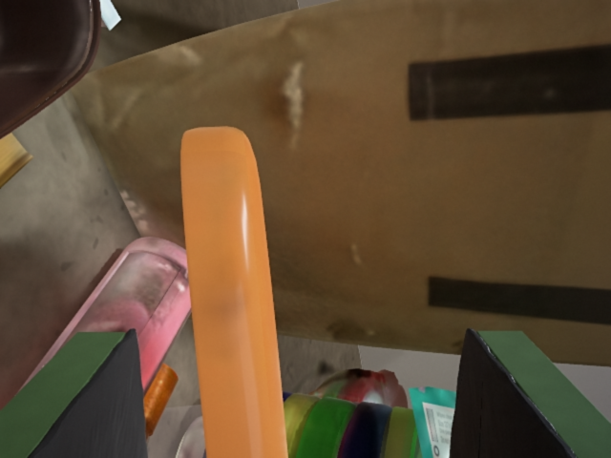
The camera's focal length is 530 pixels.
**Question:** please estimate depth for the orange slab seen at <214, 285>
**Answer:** About 0.135 metres.

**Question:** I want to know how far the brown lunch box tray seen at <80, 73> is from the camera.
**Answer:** About 0.250 metres.

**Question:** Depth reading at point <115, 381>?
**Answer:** About 0.070 metres.

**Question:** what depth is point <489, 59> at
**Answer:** About 0.305 metres.

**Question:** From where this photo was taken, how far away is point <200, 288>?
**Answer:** About 0.134 metres.

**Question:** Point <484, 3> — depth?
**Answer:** About 0.295 metres.

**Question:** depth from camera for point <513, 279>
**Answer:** About 0.379 metres.

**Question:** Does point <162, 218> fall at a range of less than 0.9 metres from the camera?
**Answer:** Yes.

